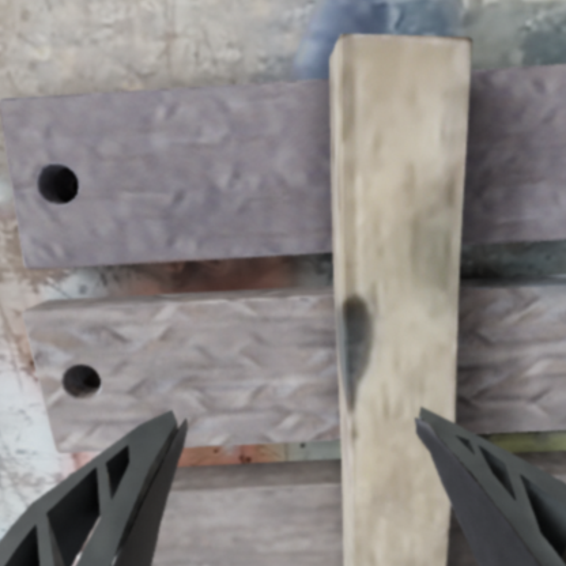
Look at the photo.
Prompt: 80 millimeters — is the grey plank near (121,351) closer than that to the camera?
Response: No

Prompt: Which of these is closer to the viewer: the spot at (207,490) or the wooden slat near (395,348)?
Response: I'd say the wooden slat near (395,348).

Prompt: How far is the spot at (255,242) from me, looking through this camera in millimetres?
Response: Around 161 millimeters.

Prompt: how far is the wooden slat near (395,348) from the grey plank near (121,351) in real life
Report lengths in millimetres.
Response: Looks like 116 millimeters.

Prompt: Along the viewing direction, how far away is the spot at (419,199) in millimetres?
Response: Around 139 millimeters.

